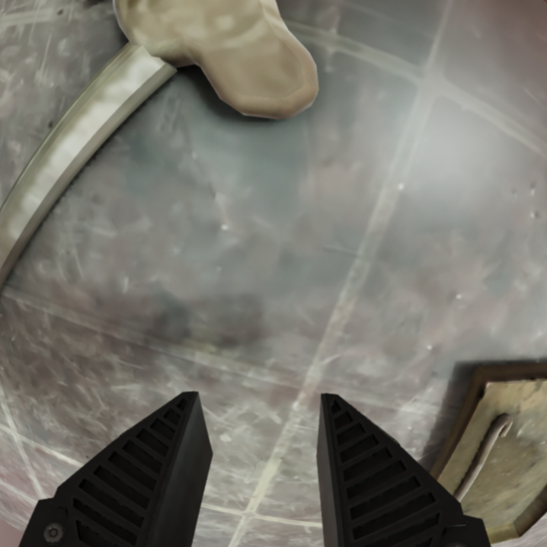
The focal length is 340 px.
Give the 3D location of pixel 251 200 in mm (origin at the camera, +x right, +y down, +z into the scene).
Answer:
(-9, -29, 133)

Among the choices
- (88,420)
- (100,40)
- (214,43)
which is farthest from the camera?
(88,420)

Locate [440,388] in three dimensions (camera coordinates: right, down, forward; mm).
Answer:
(93, 62, 162)

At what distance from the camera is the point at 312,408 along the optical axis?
171mm

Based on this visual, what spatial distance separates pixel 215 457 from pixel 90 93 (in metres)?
0.209

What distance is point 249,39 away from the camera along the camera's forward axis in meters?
0.087

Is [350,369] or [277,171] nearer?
[277,171]

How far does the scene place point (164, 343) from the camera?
161mm

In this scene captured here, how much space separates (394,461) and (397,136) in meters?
0.114

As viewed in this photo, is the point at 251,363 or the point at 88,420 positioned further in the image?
the point at 88,420

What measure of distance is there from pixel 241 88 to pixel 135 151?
0.192 feet

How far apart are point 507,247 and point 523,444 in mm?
160

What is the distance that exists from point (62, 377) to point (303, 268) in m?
0.164

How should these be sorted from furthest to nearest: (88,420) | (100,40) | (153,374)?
(88,420) → (153,374) → (100,40)

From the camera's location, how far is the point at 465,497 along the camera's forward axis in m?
0.198

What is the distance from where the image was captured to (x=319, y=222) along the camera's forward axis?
0.135 metres

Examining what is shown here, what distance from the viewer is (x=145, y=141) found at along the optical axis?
4.95 inches

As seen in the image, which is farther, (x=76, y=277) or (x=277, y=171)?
(x=76, y=277)

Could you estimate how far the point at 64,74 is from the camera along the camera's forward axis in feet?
0.374

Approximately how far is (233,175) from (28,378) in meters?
0.194

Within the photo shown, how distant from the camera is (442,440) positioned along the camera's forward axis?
178 millimetres

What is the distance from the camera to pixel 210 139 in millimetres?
125

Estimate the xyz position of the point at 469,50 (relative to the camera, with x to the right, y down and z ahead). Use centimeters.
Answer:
(7.9, -9.5, 10.2)
